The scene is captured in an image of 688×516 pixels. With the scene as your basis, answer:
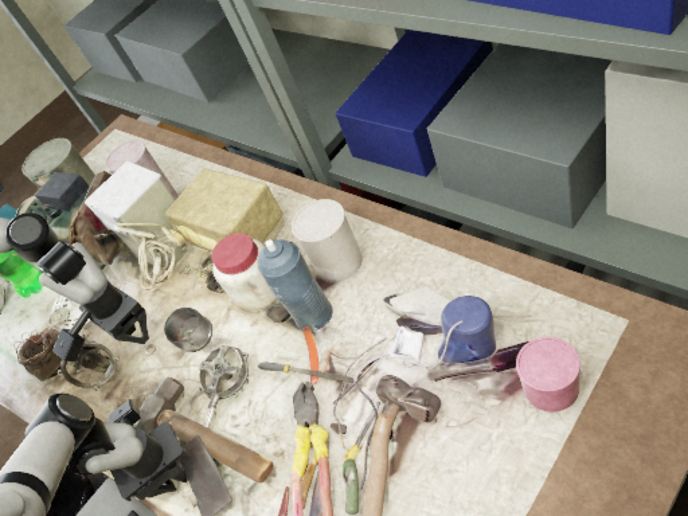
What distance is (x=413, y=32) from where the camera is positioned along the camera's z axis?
4.647ft

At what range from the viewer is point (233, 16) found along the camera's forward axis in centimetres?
115.4

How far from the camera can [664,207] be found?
1.03 metres

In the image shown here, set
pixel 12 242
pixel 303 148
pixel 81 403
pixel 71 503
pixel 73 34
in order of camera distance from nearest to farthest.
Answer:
pixel 81 403, pixel 12 242, pixel 303 148, pixel 71 503, pixel 73 34

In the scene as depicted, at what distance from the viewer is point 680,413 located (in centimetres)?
86.5

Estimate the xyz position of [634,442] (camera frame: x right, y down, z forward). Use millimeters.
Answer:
(377, 239, 859)

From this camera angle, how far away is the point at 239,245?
1.14 meters

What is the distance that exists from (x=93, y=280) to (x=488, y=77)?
2.521 feet

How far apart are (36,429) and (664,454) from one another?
30.08 inches

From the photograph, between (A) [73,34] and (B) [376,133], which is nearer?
(B) [376,133]

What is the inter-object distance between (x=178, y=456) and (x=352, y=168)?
2.303 feet

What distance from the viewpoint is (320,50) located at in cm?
171.3

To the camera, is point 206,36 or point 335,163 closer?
point 335,163

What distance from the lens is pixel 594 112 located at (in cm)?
106.9

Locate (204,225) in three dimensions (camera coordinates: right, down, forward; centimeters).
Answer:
(-25.3, -6.0, 120.8)

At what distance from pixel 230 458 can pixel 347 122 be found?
685mm

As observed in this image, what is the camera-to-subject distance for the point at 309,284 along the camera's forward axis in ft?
3.44
